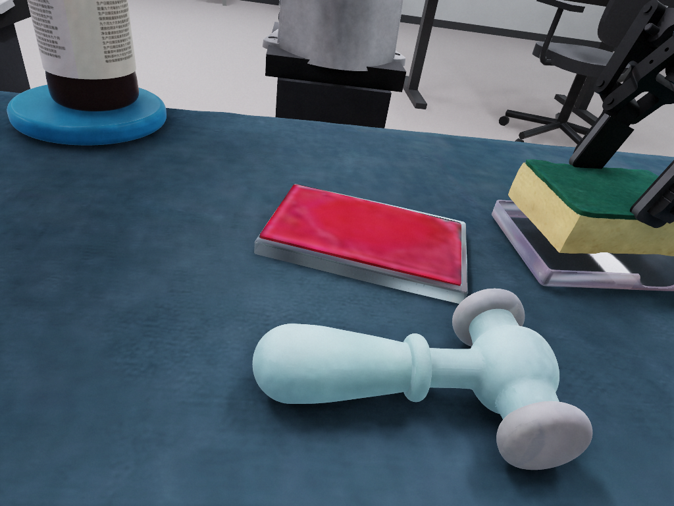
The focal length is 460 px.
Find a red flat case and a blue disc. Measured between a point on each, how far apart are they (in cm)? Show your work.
Red flat case: at (316, 218), depth: about 28.7 cm
Blue disc: at (52, 122), depth: about 33.6 cm
Offset across the image: about 20.8 cm
Depth offset = 33.6 - 28.7 = 4.9 cm
Total distance = sqrt(offset across the image^2 + depth offset^2) = sqrt(20.8^2 + 4.9^2) = 21.4 cm
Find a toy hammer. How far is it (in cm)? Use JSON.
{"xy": [503, 353], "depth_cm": 18.1}
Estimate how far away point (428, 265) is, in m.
0.26
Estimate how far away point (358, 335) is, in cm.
18.4
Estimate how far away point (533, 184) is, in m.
0.29
